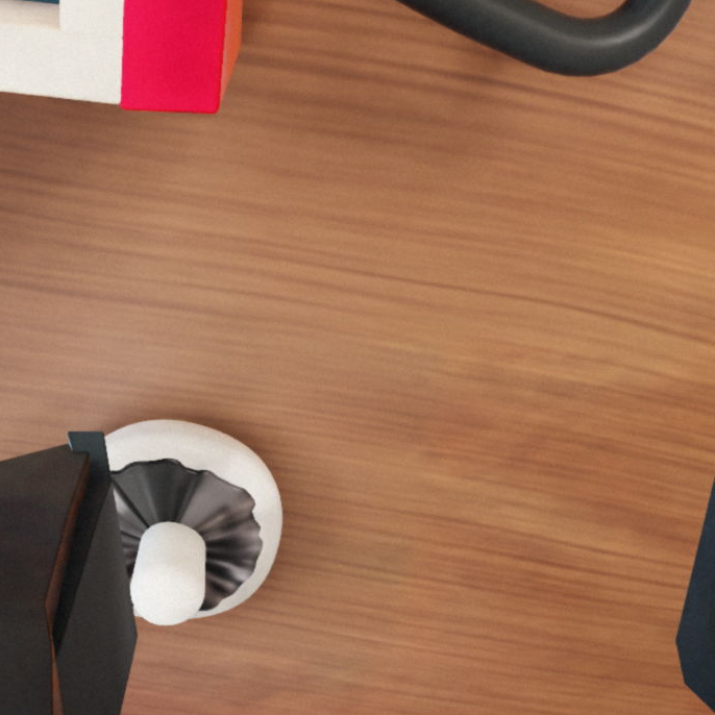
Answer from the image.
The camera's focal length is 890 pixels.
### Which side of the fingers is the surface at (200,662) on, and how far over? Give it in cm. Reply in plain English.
With respect to the gripper tips, the lateral displacement of the surface at (200,662) is 3.7 centimetres left.

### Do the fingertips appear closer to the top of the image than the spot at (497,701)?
Yes.

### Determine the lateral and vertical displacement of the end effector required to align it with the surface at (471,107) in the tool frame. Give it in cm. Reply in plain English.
The alignment correction needed for the surface at (471,107) in gripper coordinates is 2.1 centimetres right and 2.8 centimetres up.

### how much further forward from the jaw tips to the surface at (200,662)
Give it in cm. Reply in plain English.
In the gripper's forward direction, the gap from the tips to the surface at (200,662) measures 10.2 centimetres.

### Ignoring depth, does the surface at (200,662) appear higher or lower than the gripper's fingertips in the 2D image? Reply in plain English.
In the 2D image, the surface at (200,662) appears lower than the gripper's fingertips.

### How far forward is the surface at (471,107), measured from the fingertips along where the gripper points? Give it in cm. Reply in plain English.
The forward distance from the fingertips along the approach axis to the surface at (471,107) is 10.2 centimetres.

